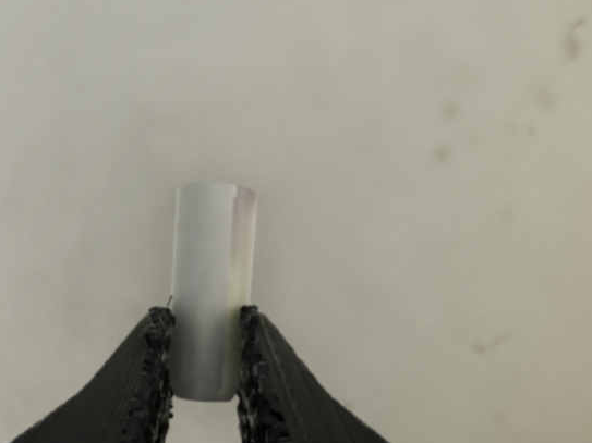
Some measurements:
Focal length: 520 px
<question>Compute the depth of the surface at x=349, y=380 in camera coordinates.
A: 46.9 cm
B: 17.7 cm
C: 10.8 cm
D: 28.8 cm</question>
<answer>B</answer>
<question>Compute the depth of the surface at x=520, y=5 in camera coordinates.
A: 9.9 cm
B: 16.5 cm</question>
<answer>B</answer>
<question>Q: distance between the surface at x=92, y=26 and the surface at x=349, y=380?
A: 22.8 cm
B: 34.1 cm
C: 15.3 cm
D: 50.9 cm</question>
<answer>C</answer>
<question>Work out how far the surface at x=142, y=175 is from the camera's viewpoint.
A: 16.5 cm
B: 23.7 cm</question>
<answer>A</answer>
